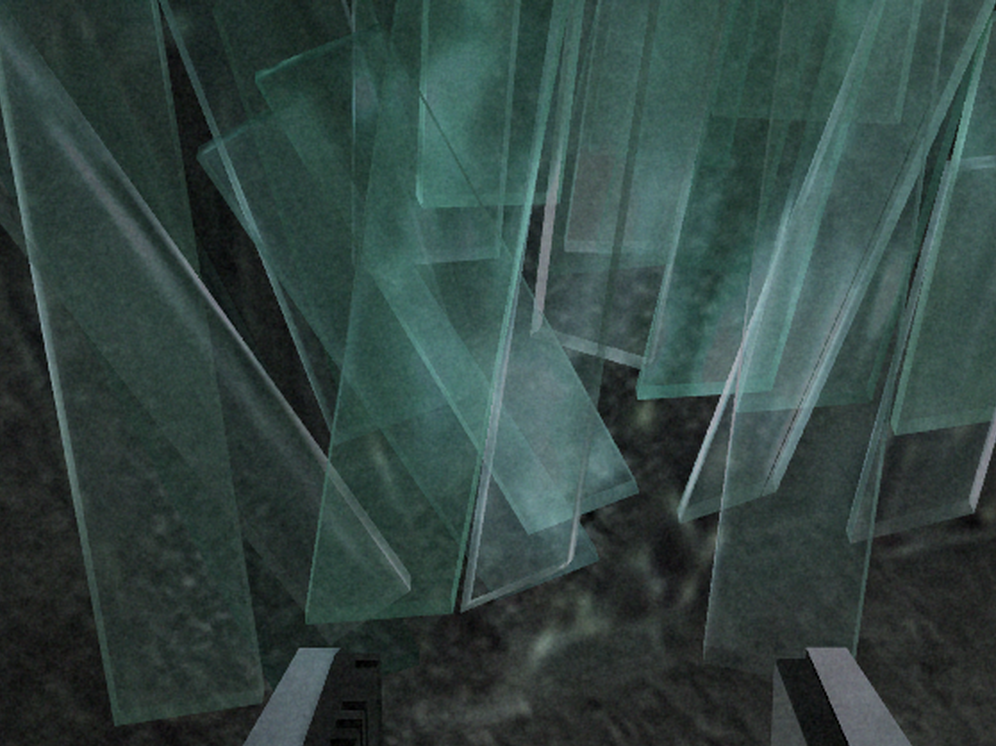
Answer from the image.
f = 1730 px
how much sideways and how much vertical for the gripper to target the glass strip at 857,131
1.7 inches to the right, then 1.8 inches up
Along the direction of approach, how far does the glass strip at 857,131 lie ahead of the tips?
4.3 inches
